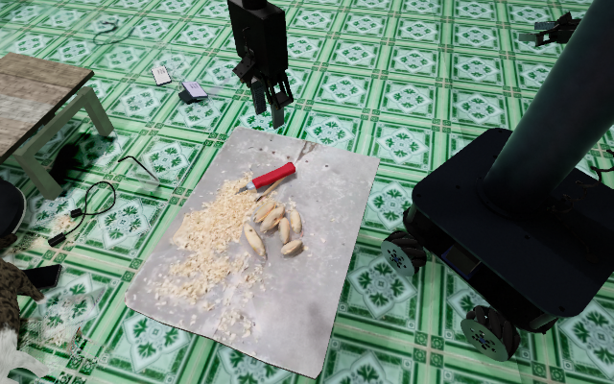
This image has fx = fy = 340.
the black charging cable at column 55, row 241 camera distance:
123.9cm
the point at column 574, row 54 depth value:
64.0cm
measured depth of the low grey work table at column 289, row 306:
80.3cm
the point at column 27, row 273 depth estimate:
116.6cm
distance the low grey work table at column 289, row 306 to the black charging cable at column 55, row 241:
97.2cm
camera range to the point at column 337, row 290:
82.3cm
